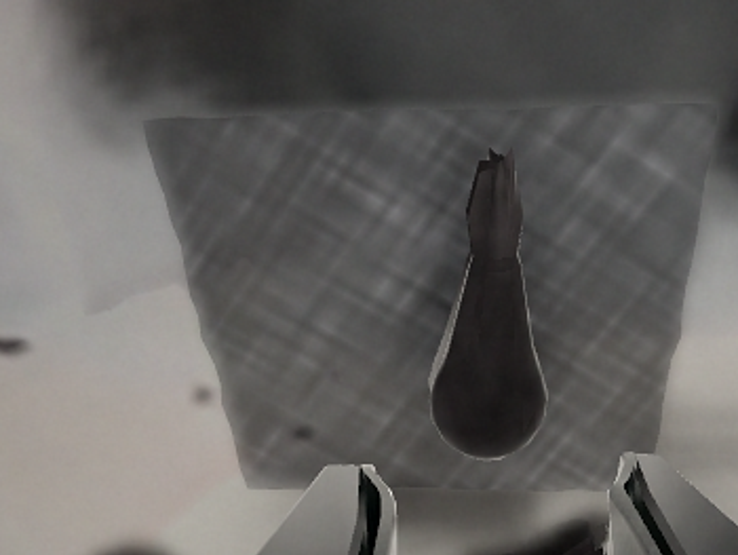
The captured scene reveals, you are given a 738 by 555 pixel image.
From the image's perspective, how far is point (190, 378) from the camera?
0.519 ft

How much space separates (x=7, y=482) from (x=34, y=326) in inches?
0.82

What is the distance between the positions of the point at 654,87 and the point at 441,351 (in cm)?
3.3

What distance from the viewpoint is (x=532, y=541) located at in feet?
0.546

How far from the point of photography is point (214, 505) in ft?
0.545

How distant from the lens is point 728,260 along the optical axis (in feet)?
0.486

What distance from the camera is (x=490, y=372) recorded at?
14.2cm

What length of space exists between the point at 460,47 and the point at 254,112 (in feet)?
0.068

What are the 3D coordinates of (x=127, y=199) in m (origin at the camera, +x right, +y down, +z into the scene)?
(-0.024, -0.008, 0.148)

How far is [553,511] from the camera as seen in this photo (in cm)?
16.4

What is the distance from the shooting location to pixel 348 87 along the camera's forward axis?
14.1 centimetres

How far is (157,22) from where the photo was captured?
0.139 meters

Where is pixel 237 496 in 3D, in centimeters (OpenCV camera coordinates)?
(-1.5, 2.4, 16.6)

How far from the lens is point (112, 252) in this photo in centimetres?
15.1

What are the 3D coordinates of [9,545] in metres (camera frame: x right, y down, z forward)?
(-0.041, 0.030, 0.170)
